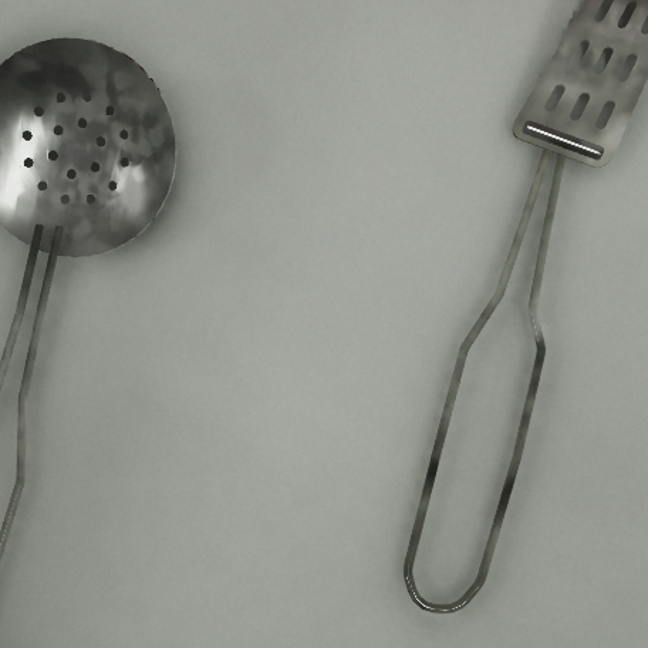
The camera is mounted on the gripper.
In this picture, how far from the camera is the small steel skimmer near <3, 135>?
24.6 cm
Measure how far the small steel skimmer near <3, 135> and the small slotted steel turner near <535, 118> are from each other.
11.8 cm
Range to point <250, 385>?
24.3 cm
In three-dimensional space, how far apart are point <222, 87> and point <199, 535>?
10.3 cm
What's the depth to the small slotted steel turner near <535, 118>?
26.3 cm
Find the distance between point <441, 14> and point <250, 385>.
10.0 cm
